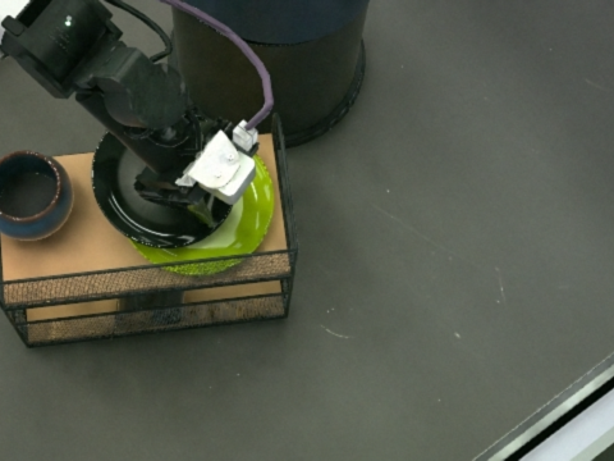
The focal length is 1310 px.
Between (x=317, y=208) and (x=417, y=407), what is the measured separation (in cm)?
25.8

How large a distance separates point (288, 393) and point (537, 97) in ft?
1.545

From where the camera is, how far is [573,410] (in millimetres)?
1549

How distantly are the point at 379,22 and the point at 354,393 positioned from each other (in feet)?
1.511

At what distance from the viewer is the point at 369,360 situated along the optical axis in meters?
1.477

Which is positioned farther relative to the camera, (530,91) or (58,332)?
(530,91)

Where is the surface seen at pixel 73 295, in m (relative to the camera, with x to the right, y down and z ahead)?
(-0.231, 0.064, 1.293)

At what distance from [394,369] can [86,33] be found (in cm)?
54.6

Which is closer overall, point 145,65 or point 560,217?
point 145,65

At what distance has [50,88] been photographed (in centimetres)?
116.6

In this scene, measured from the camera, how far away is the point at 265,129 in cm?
151.7

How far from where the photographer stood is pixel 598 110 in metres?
1.586

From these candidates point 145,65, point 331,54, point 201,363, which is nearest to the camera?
point 145,65

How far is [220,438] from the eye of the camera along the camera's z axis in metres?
1.442

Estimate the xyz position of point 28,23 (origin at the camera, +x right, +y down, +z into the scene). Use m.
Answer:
(-0.240, -0.179, 1.131)

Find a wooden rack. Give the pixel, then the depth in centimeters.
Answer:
(81, 283), 126.0 centimeters

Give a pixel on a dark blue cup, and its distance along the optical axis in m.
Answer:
(45, 191), 1.331 m

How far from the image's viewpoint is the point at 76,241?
1.323 m

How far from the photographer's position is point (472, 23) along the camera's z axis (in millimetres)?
1614
